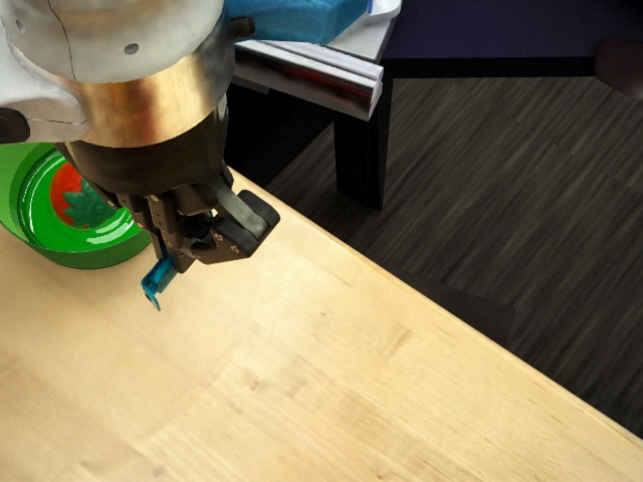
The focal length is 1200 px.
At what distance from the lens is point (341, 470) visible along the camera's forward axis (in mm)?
693

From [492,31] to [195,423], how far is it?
0.506 metres

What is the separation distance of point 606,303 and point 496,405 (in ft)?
3.677

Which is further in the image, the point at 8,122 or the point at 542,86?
the point at 542,86

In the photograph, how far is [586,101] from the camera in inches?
76.84

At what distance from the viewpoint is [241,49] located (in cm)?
98.9

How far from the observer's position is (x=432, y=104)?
1953 mm

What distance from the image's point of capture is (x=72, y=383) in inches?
28.18

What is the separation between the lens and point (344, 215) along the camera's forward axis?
186.0 centimetres

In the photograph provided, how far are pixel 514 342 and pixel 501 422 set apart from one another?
106.7 cm

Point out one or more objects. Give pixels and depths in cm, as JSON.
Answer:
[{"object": "blue clip", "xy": [162, 275], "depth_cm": 65.3}]

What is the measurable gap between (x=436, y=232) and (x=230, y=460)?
3.874 feet

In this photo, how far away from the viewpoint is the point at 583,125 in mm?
1931

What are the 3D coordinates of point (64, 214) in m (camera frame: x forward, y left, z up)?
(0.731, 0.157, 0.016)

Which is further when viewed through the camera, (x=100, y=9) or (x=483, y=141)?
(x=483, y=141)

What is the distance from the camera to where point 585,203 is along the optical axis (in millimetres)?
1865

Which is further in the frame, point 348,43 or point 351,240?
point 351,240

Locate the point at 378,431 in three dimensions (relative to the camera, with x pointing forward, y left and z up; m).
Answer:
(0.704, -0.033, -0.112)
